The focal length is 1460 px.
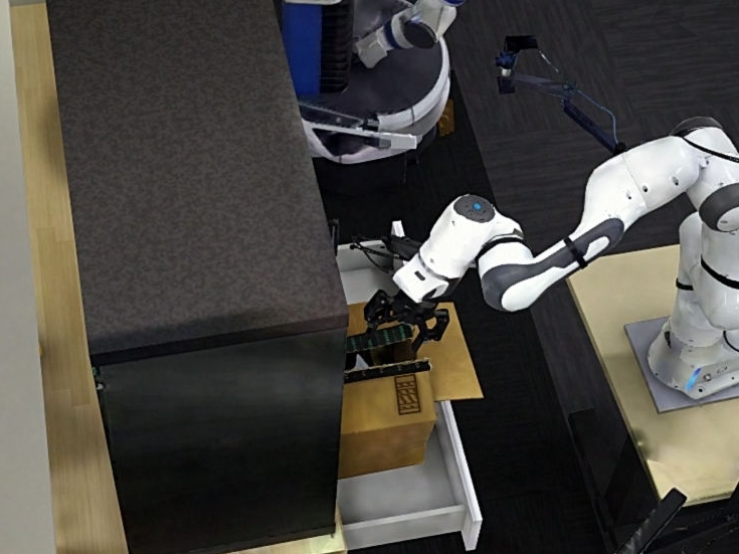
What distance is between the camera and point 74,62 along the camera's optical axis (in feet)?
8.121

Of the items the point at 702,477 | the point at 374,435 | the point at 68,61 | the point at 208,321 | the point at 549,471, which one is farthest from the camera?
the point at 549,471

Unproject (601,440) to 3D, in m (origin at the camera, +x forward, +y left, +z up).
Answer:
(3.802, -0.605, -0.427)

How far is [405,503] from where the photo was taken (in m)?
3.043

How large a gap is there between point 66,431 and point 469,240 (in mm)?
985

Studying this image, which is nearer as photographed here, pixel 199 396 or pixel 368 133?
pixel 199 396

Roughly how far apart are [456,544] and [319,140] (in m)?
1.196

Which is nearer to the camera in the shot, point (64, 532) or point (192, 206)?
point (192, 206)

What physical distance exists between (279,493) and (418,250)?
504 millimetres

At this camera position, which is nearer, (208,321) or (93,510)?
(208,321)

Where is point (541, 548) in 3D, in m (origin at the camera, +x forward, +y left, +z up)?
(3.753, -0.442, -0.697)

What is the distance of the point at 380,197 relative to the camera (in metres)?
4.393

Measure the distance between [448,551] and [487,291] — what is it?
4.747ft

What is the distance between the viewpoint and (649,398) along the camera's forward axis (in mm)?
3053

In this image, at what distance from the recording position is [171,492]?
2548 mm

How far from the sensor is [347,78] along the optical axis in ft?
13.342

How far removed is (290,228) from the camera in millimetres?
2293

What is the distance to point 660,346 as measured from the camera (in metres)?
3.021

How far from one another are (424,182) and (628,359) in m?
1.457

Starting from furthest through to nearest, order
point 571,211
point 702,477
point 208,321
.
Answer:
point 571,211 > point 702,477 > point 208,321

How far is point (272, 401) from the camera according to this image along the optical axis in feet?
7.781

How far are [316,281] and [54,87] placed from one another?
57.88 inches

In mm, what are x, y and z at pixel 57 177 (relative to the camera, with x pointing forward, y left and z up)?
(3313, 704, 225)
